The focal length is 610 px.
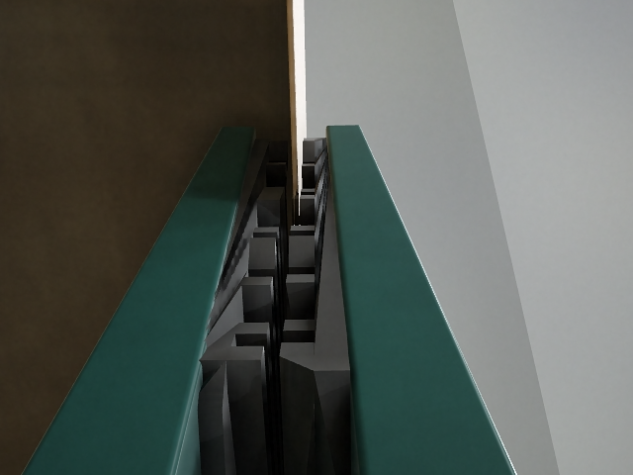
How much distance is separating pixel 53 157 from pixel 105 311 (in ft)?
0.090

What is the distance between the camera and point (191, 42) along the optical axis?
8.1cm

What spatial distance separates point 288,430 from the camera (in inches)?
1.46

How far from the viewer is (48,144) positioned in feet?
0.294

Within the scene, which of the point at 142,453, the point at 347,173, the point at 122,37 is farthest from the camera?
the point at 122,37

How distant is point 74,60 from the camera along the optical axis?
84mm

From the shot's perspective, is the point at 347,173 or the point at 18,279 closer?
the point at 347,173

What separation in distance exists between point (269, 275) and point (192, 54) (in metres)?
0.047

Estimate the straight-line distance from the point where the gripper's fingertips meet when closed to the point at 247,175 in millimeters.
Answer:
18

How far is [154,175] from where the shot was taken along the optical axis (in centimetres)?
9.1

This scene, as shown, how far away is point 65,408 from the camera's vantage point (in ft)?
0.104

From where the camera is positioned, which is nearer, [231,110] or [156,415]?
[156,415]

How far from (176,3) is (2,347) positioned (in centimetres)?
6.9

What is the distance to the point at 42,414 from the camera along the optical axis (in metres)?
0.115

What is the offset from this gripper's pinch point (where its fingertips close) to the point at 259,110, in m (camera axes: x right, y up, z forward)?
(-0.005, 0.015, 0.007)

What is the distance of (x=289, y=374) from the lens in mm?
35

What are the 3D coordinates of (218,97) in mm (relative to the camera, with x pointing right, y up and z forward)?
(-14, 19, 85)

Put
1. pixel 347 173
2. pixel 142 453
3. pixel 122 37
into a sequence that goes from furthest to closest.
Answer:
pixel 122 37, pixel 347 173, pixel 142 453

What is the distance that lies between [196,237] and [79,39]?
4.9 cm

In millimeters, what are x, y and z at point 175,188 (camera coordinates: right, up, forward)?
(-21, 7, 91)

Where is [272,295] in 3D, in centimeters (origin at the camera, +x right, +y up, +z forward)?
(-0.3, -0.4, 4.4)

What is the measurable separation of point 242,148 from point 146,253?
0.127 ft

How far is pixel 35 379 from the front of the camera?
11.1 cm

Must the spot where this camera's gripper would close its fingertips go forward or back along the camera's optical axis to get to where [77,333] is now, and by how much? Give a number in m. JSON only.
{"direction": "forward", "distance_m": 0.028}

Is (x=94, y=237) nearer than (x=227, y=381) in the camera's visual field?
No

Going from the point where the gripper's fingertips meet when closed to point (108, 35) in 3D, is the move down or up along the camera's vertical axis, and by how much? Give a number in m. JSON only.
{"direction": "up", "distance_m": 0.025}
